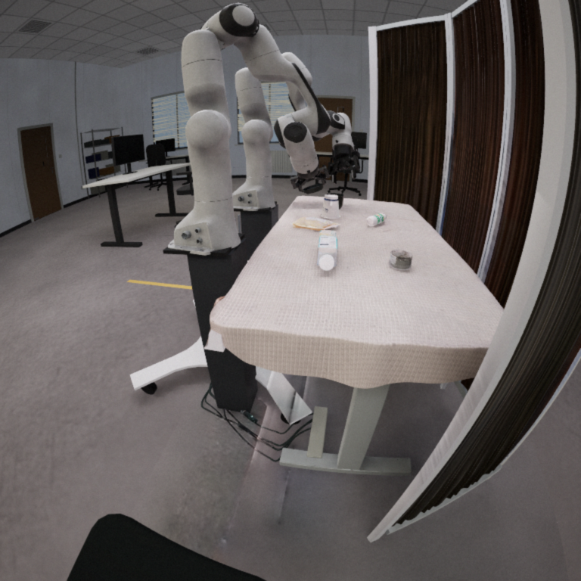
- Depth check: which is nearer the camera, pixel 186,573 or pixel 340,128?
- Out of pixel 186,573 and pixel 340,128, closest to the camera is pixel 186,573.
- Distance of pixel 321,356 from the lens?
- Measured from the camera, pixel 321,356 is 51.2 cm away.
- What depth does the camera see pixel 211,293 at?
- Pixel 211,293 lies at roughly 87.9 cm from the camera.
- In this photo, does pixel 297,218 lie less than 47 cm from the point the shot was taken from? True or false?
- false
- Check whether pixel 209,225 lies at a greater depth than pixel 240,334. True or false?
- true
